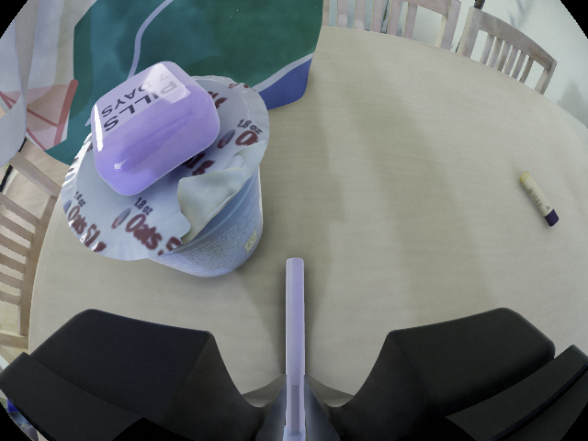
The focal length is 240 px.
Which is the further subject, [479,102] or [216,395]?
[479,102]

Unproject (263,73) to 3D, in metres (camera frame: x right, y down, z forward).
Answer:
(-0.027, -0.129, 0.181)

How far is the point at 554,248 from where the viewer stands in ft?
0.47

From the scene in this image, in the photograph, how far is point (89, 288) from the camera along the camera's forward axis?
0.430 ft

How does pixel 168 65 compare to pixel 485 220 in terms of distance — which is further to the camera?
pixel 485 220

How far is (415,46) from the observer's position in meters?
0.30

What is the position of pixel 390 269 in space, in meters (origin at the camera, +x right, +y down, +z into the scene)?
(0.062, 0.032, 0.142)

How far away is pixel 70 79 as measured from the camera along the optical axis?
0.08 m

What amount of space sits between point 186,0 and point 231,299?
19.7cm

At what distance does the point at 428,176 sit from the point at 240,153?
16.4 centimetres

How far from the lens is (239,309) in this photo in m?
0.13

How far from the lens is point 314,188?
0.548 feet

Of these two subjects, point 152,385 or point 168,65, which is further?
point 168,65

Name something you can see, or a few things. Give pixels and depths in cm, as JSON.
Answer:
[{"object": "small cream tube", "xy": [530, 184], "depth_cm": 16.3}, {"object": "chair", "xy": [469, 28], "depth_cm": 36.1}]

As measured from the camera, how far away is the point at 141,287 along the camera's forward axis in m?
0.14

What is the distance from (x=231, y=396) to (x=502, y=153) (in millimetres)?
318

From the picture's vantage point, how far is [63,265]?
0.14 m
